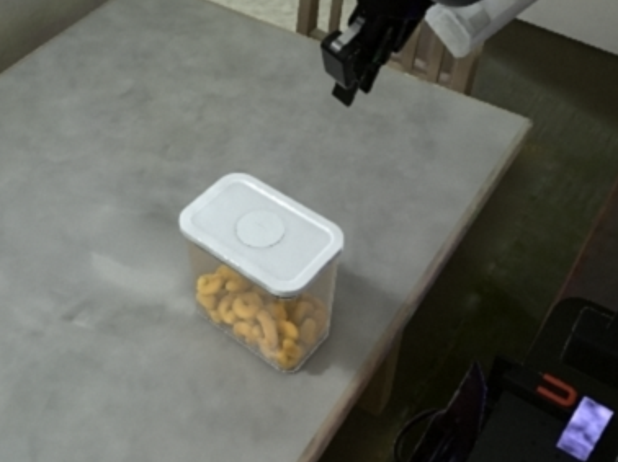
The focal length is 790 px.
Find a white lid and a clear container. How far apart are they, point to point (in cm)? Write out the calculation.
White lid: at (226, 219), depth ≈ 83.0 cm
Clear container: at (293, 333), depth ≈ 82.2 cm
Gap in the image plane ≈ 13.7 cm
Depth gap = 83.0 − 82.2 = 0.8 cm
Total distance = √(gap in the image plane² + depth gap²) = √(13.7² + 0.8²) = 13.7 cm
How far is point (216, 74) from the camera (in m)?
1.27
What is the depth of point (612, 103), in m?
2.38
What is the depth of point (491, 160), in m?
1.12
